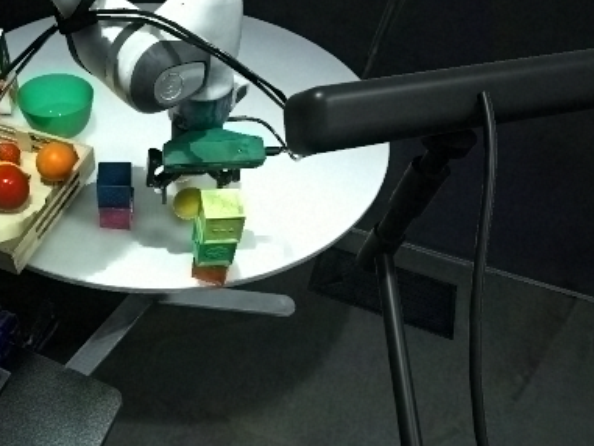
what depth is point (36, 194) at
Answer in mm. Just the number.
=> 760
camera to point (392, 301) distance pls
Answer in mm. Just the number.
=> 323
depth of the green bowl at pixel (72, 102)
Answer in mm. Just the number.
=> 925
